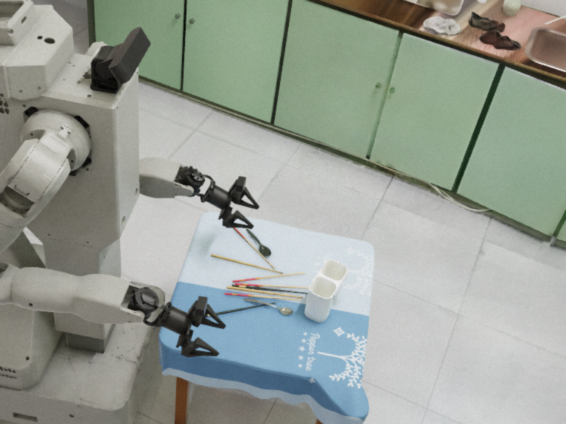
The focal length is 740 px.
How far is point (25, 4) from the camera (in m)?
1.635
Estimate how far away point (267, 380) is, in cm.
207.8
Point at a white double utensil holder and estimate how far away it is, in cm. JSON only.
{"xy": [334, 272], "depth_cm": 223.7}
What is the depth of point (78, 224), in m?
1.897
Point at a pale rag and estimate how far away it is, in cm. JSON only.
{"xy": [455, 28], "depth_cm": 302.4}
